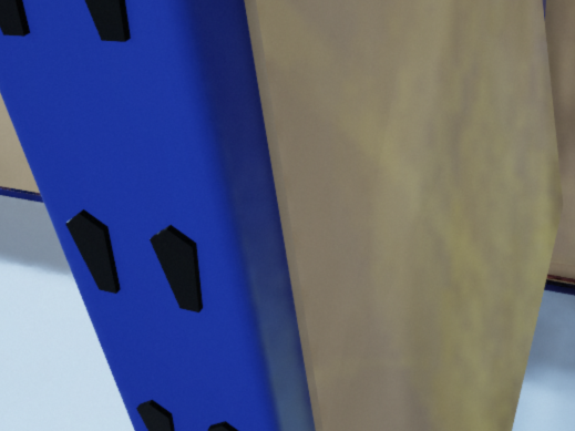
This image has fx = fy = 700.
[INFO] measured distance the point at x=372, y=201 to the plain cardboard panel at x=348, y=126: 3.0 cm
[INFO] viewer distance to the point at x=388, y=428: 20.2 cm
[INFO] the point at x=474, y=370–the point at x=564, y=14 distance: 28.7 cm
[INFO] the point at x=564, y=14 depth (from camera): 47.1 cm
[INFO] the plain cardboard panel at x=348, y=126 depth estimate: 15.0 cm
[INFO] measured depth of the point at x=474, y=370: 29.7 cm
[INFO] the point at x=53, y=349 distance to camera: 59.9 cm
